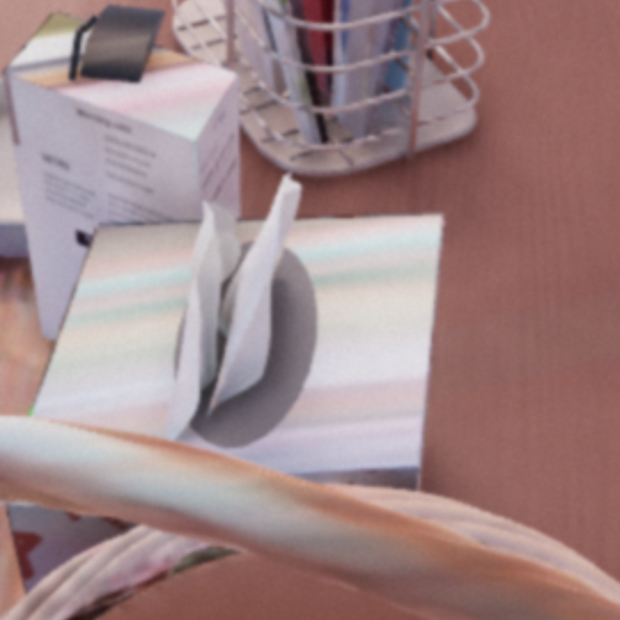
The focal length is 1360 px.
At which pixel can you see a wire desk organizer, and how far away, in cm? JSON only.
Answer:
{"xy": [430, 118], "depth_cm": 60.7}

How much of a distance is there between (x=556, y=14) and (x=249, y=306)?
0.404 metres

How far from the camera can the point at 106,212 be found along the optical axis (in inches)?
18.52

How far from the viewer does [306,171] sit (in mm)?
601

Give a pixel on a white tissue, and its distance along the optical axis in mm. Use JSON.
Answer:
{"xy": [203, 299], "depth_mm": 373}

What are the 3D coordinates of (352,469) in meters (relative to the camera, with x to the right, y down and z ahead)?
(0.011, 0.042, 0.365)

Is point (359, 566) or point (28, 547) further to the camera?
point (28, 547)

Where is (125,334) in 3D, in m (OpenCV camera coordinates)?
(-0.053, 0.007, 0.395)

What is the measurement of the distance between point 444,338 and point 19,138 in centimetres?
18.3

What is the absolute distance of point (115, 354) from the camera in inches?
15.35

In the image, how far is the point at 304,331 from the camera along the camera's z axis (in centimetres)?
39.7

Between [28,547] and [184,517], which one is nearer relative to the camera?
[184,517]

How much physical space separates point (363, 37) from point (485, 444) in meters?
0.189

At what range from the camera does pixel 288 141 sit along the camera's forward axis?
0.593 meters

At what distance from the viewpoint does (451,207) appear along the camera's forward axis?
59.3cm

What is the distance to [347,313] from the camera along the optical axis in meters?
0.403

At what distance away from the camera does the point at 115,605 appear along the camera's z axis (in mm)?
353

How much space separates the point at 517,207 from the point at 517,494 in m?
0.152
